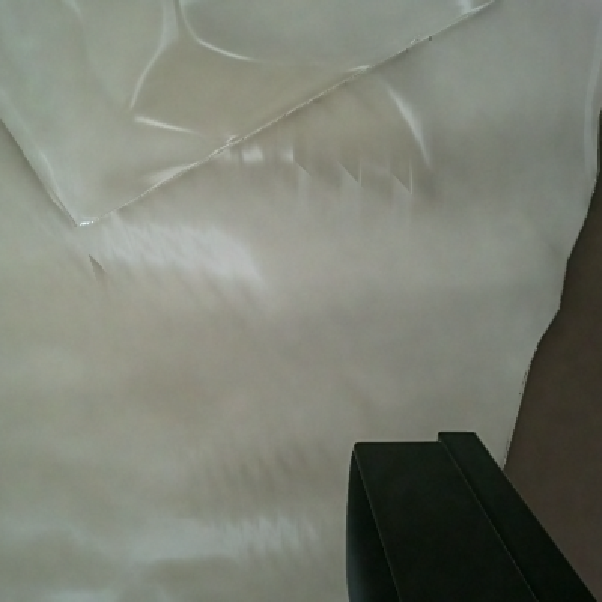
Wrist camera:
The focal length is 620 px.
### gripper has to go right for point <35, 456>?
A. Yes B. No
B. No

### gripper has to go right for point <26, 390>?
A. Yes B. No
B. No

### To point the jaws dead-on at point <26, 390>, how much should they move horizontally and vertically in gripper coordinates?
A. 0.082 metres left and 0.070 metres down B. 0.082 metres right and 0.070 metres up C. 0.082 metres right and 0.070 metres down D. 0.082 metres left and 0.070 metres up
A. 0.082 metres left and 0.070 metres down

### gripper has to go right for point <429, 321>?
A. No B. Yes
B. Yes

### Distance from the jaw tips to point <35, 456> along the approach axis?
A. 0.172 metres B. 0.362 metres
A. 0.172 metres

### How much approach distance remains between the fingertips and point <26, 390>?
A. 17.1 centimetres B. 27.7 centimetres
A. 17.1 centimetres

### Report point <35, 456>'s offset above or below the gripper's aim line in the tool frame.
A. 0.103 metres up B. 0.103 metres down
B. 0.103 metres down

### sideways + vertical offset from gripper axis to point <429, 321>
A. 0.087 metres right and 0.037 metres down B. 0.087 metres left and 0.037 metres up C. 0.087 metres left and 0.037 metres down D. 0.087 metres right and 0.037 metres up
A. 0.087 metres right and 0.037 metres down

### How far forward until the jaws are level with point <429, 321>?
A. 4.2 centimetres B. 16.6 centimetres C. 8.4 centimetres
B. 16.6 centimetres

